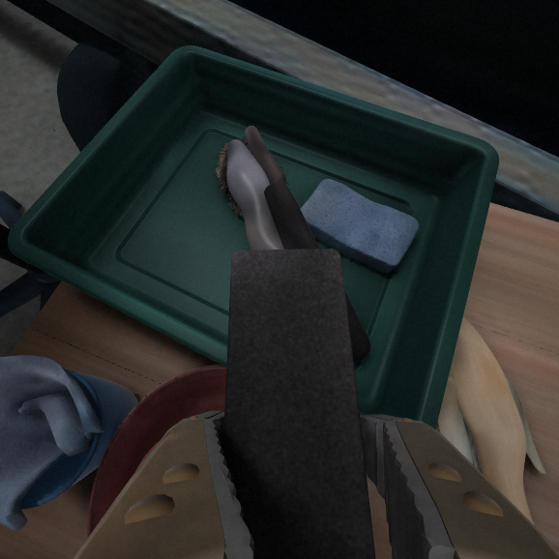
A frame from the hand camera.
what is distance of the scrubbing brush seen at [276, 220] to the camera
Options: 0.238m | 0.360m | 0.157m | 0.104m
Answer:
0.238m
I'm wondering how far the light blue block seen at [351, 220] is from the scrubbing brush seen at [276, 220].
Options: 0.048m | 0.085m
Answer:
0.085m
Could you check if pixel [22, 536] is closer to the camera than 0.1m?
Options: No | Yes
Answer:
No
